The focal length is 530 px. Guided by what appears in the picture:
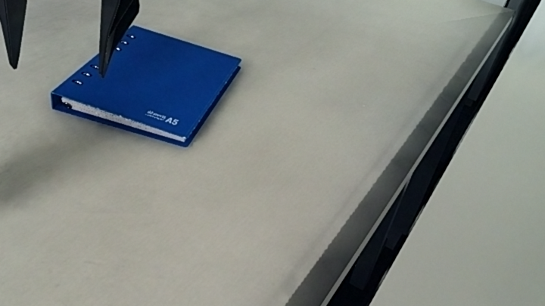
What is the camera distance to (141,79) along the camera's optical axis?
589 millimetres

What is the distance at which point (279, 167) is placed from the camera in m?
0.53

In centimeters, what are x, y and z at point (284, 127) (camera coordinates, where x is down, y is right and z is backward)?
(-2.9, 1.3, -59.2)

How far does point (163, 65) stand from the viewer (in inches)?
24.51

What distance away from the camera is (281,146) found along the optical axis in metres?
0.56

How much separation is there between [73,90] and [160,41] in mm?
157

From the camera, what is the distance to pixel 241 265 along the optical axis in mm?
427

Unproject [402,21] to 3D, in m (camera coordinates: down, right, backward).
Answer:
(-0.216, 0.211, -0.888)

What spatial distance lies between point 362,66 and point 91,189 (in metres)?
0.42

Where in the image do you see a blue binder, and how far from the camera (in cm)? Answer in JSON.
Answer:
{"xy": [149, 64], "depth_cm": 61.8}

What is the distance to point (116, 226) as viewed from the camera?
43.8cm

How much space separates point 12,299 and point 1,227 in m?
0.07

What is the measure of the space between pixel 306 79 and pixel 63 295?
413 millimetres

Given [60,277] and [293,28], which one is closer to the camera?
[60,277]

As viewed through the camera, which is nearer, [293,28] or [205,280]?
[205,280]

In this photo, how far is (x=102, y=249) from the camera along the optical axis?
1.365 ft

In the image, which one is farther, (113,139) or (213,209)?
(113,139)

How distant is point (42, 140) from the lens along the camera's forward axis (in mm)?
507
